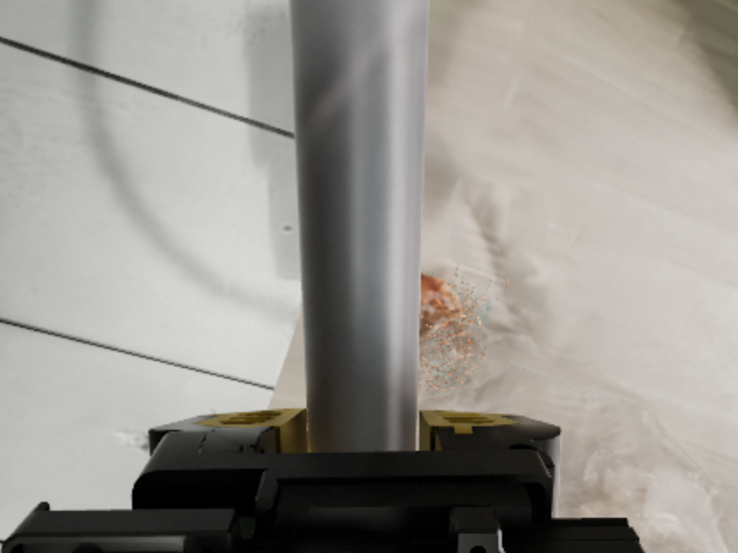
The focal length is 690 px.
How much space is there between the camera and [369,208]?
0.15 metres

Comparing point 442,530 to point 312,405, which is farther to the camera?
point 312,405

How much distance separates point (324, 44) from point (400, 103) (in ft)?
0.06

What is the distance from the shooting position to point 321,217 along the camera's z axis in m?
0.15

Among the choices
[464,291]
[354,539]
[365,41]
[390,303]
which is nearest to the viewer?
[354,539]

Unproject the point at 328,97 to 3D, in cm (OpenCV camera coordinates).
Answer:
(-0.8, -3.6, 13.9)

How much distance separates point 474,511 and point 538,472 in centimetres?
1.4

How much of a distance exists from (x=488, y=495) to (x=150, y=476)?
0.185ft

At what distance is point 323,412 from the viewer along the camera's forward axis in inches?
6.93

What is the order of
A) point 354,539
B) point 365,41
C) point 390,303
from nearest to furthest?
point 354,539
point 365,41
point 390,303

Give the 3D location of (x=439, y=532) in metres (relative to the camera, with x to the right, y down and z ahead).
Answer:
(0.011, 0.040, 0.112)

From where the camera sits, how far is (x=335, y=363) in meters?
0.17

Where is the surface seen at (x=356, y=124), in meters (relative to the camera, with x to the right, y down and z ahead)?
(-0.003, -0.031, 0.140)

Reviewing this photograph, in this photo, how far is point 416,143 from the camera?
0.15 m

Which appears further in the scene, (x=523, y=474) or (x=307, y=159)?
(x=307, y=159)

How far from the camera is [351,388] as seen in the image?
0.554 ft

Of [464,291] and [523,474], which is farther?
[464,291]

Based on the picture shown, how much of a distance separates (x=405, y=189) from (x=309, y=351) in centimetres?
4.9

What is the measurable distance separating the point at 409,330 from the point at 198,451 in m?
0.06

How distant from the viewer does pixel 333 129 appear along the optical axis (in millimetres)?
141

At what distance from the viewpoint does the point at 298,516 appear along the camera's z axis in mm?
111

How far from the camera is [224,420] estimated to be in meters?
0.16

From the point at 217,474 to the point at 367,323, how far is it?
5.3 cm
